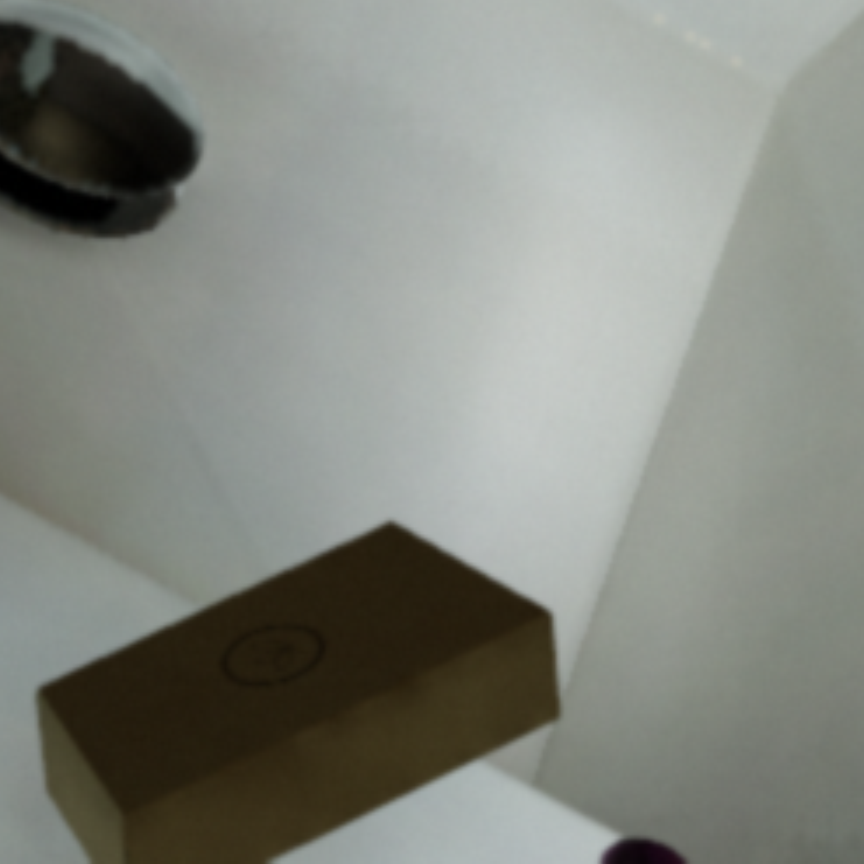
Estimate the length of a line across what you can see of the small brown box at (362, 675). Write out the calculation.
Actual size ≈ 8.5 cm
Opposite edges: (62, 817), (525, 598)
Size in the image = √((525 - 62)² + (817 - 598)²) = 512 px
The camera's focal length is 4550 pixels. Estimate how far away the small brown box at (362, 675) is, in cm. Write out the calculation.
Depth = focal length × actual size / size in the image = 4550 × 8.5 / 512 = 75.5 cm
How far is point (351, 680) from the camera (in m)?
0.743
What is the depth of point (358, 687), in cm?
74.0
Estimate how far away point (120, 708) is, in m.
0.743
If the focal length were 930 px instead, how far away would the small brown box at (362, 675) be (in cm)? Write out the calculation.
Depth = focal length × actual size / size in the image = 930 × 8.5 / 512 = 15.4 cm
